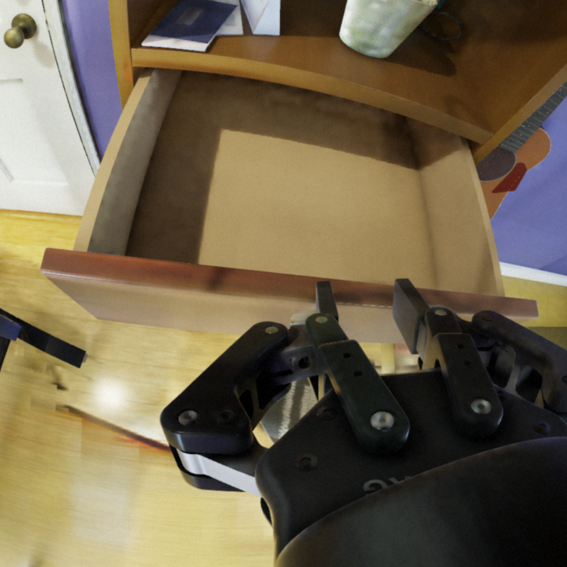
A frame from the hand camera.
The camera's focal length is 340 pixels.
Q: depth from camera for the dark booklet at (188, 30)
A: 8.6 in.
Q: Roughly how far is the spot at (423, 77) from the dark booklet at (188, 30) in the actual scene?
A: 8.8 in.
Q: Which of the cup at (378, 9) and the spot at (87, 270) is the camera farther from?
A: The cup at (378, 9).
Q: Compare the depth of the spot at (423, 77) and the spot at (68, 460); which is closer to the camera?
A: The spot at (423, 77).
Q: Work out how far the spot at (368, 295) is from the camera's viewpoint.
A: 7.7 in.
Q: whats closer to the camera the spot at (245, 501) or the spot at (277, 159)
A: The spot at (277, 159).
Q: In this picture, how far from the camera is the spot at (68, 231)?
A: 48.2 in.
